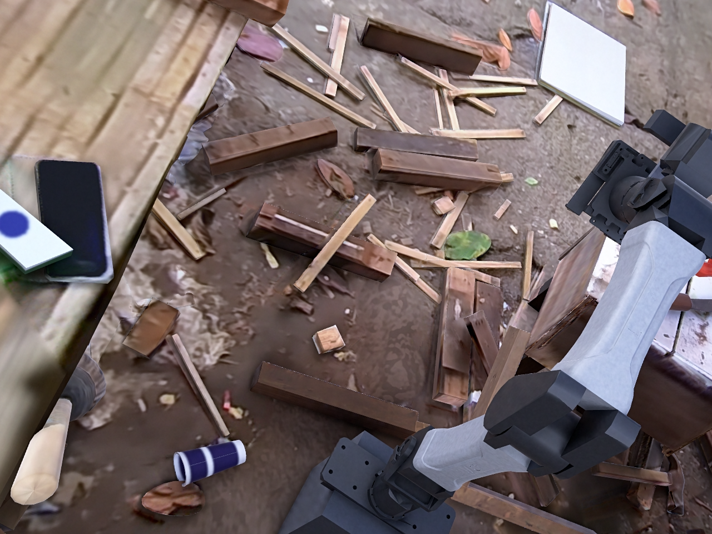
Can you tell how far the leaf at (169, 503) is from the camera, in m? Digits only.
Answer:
1.15
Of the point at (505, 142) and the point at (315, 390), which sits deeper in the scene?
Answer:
point at (505, 142)
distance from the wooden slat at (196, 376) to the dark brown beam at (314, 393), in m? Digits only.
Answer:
0.20
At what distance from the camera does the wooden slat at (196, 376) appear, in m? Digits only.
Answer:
1.26
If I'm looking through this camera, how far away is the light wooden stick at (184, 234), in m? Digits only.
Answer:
1.37
